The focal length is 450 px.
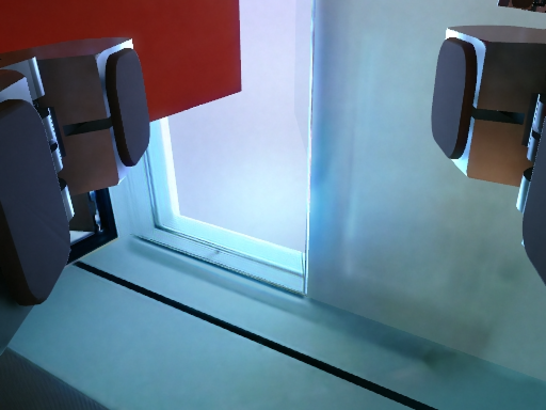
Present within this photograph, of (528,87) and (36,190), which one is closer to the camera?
(36,190)

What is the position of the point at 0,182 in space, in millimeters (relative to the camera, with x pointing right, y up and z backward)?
(-36, 3, -60)

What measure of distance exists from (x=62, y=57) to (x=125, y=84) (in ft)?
0.064

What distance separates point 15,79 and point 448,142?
0.102 m

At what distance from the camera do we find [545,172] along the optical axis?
0.238 ft

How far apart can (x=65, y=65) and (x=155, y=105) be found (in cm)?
88.8

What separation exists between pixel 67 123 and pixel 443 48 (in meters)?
0.103

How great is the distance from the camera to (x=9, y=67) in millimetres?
82

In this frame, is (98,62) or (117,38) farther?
(117,38)

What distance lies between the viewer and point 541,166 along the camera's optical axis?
0.243 feet

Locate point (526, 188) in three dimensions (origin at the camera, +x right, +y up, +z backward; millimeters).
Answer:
(55, 4, -99)

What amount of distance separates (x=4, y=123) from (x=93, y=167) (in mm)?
52

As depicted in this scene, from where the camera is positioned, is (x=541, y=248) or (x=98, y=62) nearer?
(x=541, y=248)

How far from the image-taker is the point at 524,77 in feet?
0.330

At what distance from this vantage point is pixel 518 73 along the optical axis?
101mm

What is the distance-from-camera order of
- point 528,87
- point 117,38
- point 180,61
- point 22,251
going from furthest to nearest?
1. point 180,61
2. point 117,38
3. point 528,87
4. point 22,251

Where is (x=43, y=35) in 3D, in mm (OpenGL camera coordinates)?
(-367, 270, -724)

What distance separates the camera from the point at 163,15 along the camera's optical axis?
906 millimetres

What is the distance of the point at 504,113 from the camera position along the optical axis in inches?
4.42

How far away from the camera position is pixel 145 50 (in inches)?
35.17

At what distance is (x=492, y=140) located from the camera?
109mm

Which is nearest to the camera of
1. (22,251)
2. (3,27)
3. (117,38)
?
(22,251)

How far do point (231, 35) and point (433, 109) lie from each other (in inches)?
40.48
